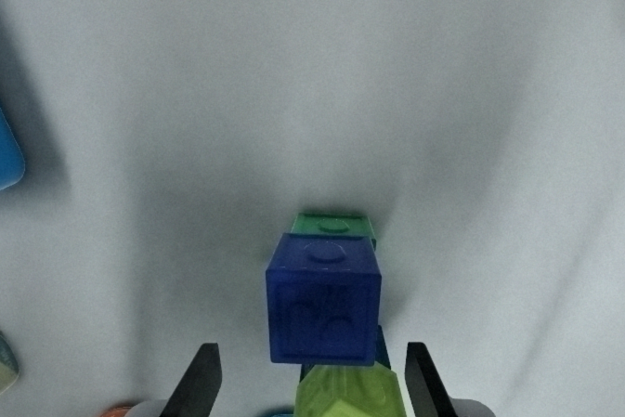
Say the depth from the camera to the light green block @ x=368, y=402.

19.3 centimetres

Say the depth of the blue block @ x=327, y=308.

15.6 centimetres

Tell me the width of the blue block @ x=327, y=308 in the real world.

5.3 centimetres

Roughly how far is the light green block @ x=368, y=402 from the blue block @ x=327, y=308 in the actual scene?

7.7 centimetres

